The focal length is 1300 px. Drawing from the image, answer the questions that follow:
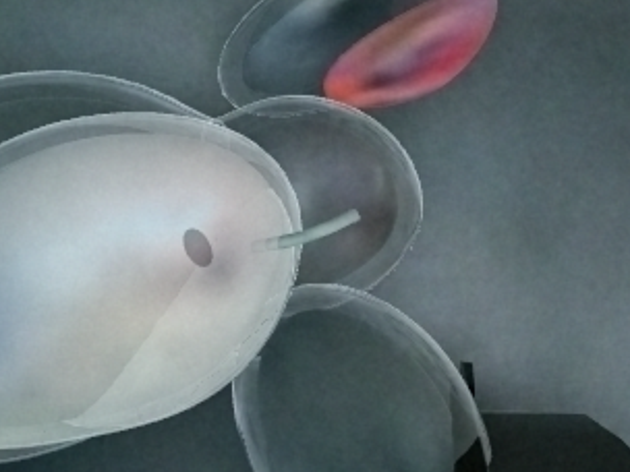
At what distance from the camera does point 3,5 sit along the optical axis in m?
0.097

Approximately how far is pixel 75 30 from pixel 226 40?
1.2cm

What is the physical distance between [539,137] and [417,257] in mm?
15

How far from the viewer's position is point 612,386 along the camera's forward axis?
11.3cm

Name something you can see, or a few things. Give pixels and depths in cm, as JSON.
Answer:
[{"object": "grey plush toy", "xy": [79, 249], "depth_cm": 7.8}]

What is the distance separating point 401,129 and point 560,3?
1.8cm

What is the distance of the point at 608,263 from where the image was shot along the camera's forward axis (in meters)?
0.109

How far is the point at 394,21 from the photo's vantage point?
0.095 metres

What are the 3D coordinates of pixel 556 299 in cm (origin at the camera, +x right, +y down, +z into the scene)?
(2.1, 0.5, 11.2)

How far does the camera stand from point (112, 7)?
0.099 meters

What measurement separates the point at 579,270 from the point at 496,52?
21mm

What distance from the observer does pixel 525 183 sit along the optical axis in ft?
0.352

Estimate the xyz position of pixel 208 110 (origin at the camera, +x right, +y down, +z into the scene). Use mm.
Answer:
(-9, -10, 106)

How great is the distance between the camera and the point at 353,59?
9.6 centimetres

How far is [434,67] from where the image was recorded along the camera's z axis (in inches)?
3.93
